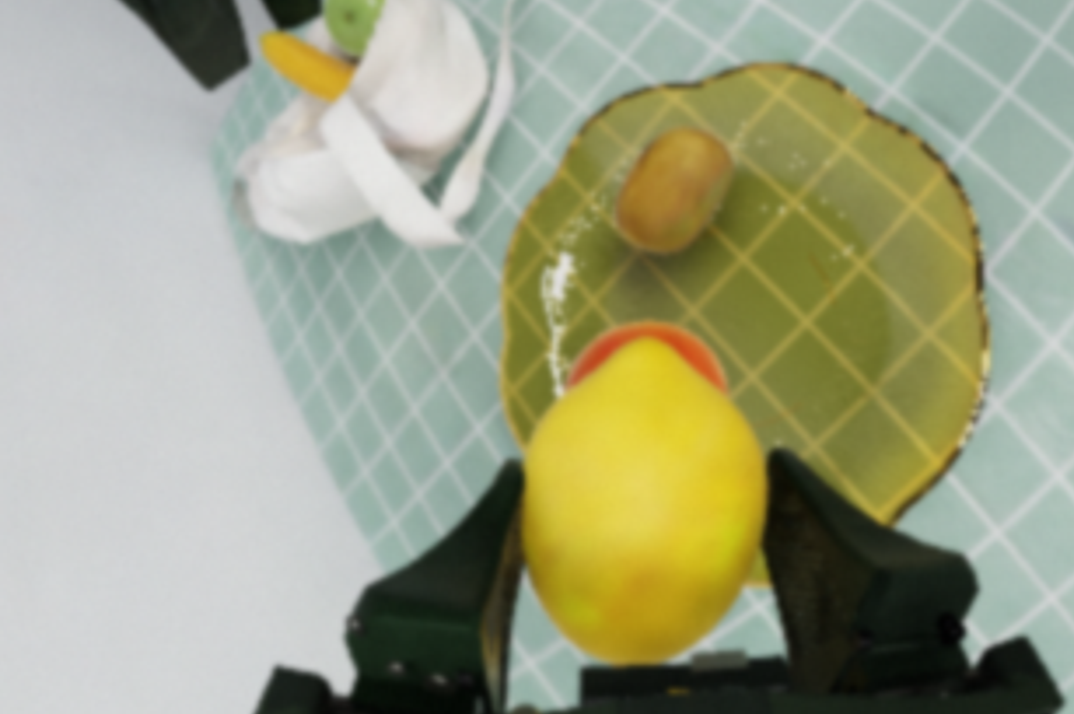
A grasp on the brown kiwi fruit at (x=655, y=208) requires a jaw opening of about 46 mm.
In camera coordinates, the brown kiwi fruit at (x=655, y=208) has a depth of 281 mm.
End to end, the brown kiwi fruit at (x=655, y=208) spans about 64 mm.
